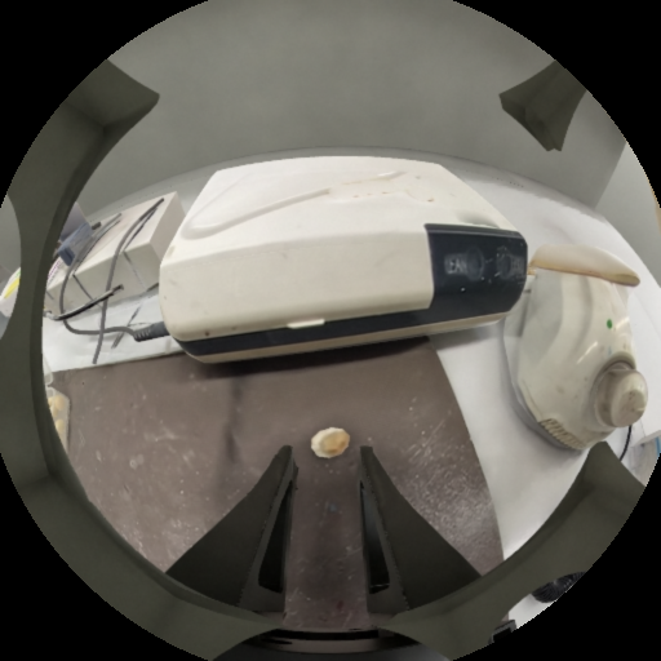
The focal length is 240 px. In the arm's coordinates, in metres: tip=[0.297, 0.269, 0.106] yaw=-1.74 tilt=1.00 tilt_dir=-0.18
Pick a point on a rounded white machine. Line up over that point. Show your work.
Rounded white machine: pixel (580, 333)
Where the gripper would land: (326, 456)
Gap right in the image ≈ 0.131 m
Gap up in the image ≈ 0.035 m
Image right, in the arm's axes = (cos(yaw), sin(yaw)) = (cos(-1.74), sin(-1.74)) = (-0.168, -0.986)
Image up, in the arm's axes = (-sin(yaw), cos(yaw)) = (0.986, -0.168)
Move = gap right × image right + gap up × image up = 0.131 × (-0.168, -0.986) + 0.035 × (0.986, -0.168) = (0.013, -0.135) m
New position = tip + move = (0.297, 0.269) + (0.013, -0.135) = (0.310, 0.134) m
Distance to move = √(0.013² + (-0.135)²) = 0.136 m
Lined up already (within 0.02 m)? 0.136 ≥ 0.02, so no
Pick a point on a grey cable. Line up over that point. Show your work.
Grey cable: pixel (136, 333)
Where the gripper would land: (326, 456)
Gap right in the image ≈ -0.113 m
Gap up in the image ≈ 0.052 m
Image right, in the arm's axes = (cos(yaw), sin(yaw)) = (cos(-1.74), sin(-1.74)) = (-0.168, -0.986)
Image up, in the arm's axes = (-sin(yaw), cos(yaw)) = (0.986, -0.168)
Move = gap right × image right + gap up × image up = -0.113 × (-0.168, -0.986) + 0.052 × (0.986, -0.168) = (0.070, 0.103) m
New position = tip + move = (0.297, 0.269) + (0.070, 0.103) = (0.367, 0.372) m
Distance to move = √(0.070² + 0.103²) = 0.125 m
Lined up already (within 0.02 m)? 0.125 ≥ 0.02, so no
